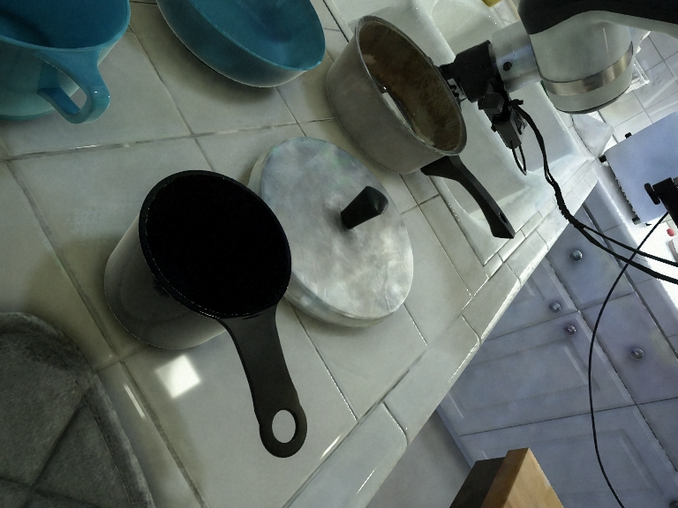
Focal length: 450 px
- Estimate the distance between the camera and the black measuring cup at column 161, row 267.
- Approximately 0.249 m
- What's the range from the camera to the grey saucepan at column 408, row 74?
- Approximately 0.521 m
- Please report the distance between the lens and the spot at column 274, row 55.
- Approximately 0.402 m
- Checking: how far is the spot at column 455, row 466 from the grey saucepan at column 408, row 74?
- Approximately 1.617 m
- Tell me the distance from the viewpoint to the spot at column 641, row 190.
- Approximately 1.197 m
- Nearer to camera: the spot at column 145, row 92, or the spot at column 455, row 466?
- The spot at column 145, row 92
- If I drew a straight line from the black measuring cup at column 161, row 267 to the spot at column 133, row 414, how long would it be?
- Approximately 0.078 m
